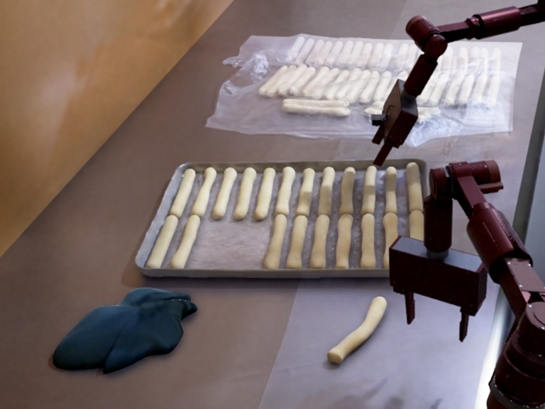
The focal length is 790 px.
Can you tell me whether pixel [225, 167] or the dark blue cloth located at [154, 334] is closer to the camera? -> The nearer one is the dark blue cloth located at [154, 334].
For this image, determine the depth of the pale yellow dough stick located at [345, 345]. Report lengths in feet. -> Somewhere near 4.9 ft.
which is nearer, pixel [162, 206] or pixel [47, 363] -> I'd say pixel [47, 363].
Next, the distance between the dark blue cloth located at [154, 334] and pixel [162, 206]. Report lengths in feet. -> Roughly 1.5 ft in a straight line.
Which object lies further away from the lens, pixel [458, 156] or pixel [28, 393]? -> That would be pixel [458, 156].
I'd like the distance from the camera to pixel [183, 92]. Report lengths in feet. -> Its depth is about 8.5 ft.
